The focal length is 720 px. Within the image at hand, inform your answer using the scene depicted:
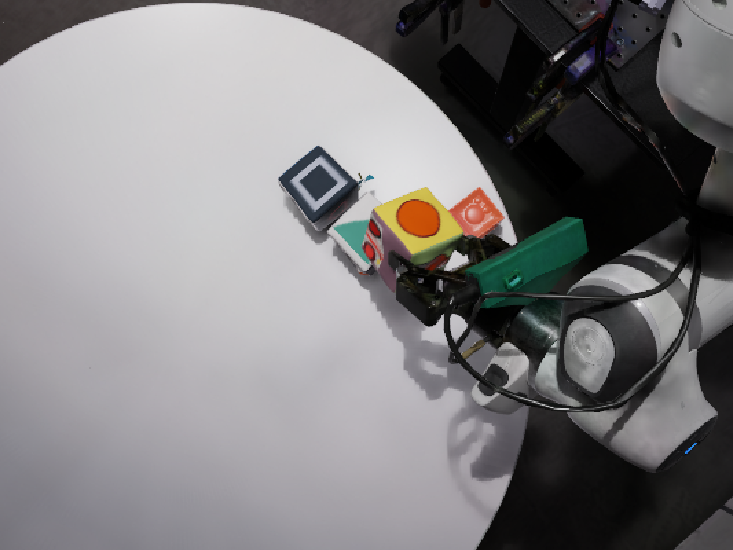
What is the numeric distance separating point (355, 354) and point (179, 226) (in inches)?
12.29

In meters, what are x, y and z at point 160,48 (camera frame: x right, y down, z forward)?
(-0.304, -0.333, 1.051)

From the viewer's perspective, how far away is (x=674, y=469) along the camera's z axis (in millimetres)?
1643

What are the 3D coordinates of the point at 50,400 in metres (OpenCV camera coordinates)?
(-0.451, 0.180, 1.018)

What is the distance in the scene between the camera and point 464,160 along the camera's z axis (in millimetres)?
1004

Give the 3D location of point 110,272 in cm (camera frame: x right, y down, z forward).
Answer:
(-36.8, -0.3, 102.7)

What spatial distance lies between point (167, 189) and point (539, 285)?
23.65 inches

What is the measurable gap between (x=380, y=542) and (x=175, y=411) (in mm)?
335

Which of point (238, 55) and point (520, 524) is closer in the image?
point (238, 55)

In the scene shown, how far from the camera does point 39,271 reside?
1.04m

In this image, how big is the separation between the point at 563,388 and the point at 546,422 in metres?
1.11

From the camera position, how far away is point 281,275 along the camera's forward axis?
100.9cm

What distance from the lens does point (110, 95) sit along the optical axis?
1.05 metres

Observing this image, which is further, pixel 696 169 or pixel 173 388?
pixel 696 169

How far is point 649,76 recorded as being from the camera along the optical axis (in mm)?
950

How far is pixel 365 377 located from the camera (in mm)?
988

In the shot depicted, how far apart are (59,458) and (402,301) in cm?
59.0

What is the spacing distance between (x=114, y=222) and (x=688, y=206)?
2.536 ft

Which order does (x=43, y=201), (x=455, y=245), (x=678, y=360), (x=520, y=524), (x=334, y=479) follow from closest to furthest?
(x=678, y=360)
(x=455, y=245)
(x=334, y=479)
(x=43, y=201)
(x=520, y=524)

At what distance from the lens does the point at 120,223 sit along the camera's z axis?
1.03 meters

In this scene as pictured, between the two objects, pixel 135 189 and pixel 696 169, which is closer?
pixel 135 189

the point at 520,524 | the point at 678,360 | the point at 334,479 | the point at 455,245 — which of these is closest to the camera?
the point at 678,360

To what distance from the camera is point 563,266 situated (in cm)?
65.6
